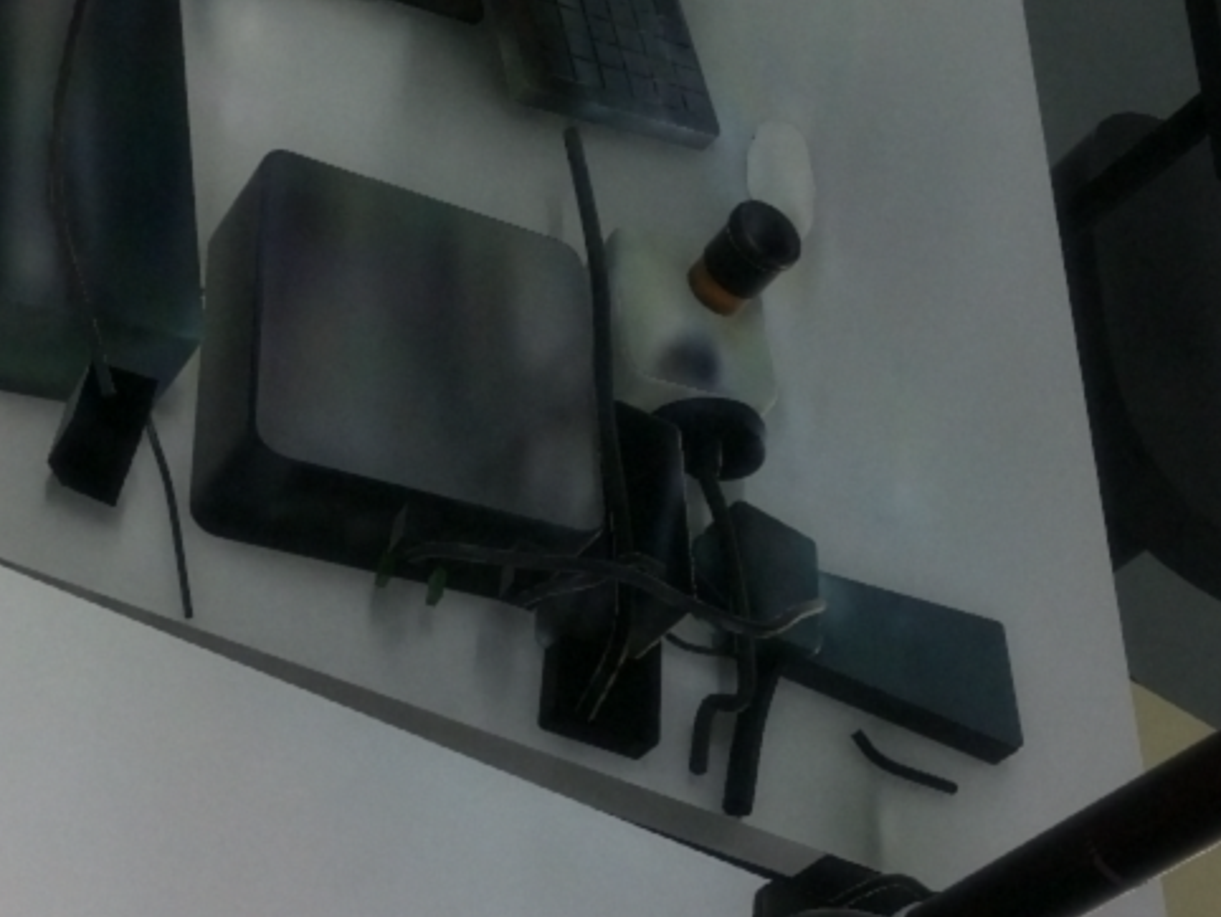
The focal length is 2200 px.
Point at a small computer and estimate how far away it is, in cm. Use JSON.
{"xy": [444, 322], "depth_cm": 82.0}
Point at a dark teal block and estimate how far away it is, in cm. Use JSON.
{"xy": [867, 667], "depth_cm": 89.3}
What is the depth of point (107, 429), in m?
0.716
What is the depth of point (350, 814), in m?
0.708
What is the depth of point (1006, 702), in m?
0.926
